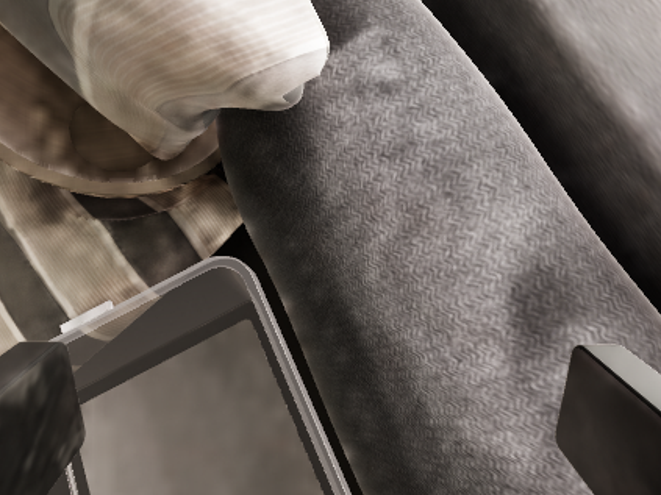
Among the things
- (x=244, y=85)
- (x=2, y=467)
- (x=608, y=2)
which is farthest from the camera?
(x=608, y=2)

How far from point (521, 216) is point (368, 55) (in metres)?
0.123

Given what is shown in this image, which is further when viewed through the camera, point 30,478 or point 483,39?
point 483,39

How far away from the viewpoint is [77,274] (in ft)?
1.577

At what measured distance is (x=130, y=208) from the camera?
53.9 cm

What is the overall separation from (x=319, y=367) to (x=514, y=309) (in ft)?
0.589

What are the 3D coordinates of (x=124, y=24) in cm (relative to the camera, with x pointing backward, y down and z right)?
(-19.7, -10.7, -10.0)

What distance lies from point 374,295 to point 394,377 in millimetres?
50

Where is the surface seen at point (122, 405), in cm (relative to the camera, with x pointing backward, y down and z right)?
(-56.9, 22.3, -29.4)

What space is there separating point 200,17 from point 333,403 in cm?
27.9

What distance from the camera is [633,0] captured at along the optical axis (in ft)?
0.736

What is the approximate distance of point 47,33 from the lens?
0.864 ft

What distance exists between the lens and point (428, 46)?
0.241 m

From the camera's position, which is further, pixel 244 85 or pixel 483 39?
pixel 483 39

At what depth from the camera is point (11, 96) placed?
473 millimetres

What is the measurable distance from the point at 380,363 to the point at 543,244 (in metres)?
0.114

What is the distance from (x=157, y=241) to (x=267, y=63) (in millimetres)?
377

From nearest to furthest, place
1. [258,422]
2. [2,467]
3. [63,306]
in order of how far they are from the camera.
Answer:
[2,467] → [63,306] → [258,422]

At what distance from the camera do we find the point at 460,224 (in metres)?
0.216

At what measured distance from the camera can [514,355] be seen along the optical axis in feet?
0.663

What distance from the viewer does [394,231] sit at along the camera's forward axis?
23.3cm

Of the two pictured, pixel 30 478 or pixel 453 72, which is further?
pixel 453 72

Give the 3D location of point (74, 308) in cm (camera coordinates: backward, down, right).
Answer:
(-48.3, 7.3, -30.7)
